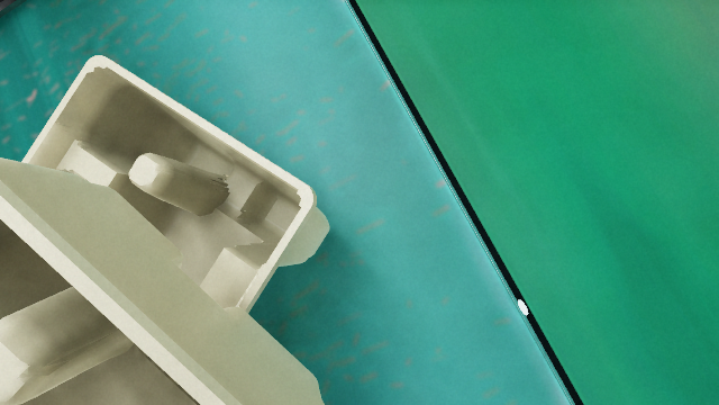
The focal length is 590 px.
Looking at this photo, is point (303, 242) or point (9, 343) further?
point (303, 242)

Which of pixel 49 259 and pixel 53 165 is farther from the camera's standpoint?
pixel 53 165

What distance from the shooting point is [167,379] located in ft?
0.665

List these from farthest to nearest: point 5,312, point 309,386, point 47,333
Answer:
point 309,386
point 5,312
point 47,333

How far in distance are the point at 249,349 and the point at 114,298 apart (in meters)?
0.065

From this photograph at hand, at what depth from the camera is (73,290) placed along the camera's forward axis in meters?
0.175

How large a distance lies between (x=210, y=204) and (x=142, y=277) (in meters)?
0.186

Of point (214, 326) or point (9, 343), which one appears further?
point (214, 326)

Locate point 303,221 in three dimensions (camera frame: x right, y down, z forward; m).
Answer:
(-0.025, 0.008, 0.260)

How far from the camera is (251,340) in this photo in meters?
0.194

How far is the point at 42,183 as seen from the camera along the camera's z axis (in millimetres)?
161

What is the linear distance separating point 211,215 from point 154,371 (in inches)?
6.17

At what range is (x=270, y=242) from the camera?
1.130 ft

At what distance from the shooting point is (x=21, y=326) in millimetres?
145

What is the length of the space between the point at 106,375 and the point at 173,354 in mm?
95

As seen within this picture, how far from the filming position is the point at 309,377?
213 mm

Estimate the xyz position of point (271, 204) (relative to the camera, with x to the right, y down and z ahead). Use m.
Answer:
(-0.056, 0.001, 0.372)

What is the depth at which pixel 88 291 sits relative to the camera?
0.125 metres

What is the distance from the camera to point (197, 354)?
0.477 ft

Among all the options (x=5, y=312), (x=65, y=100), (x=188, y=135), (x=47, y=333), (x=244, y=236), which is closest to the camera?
(x=47, y=333)

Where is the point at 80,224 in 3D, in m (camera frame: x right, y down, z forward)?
(-0.075, 0.006, 0.157)

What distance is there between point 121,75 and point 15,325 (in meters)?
0.175

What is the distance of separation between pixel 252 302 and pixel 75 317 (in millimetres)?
102
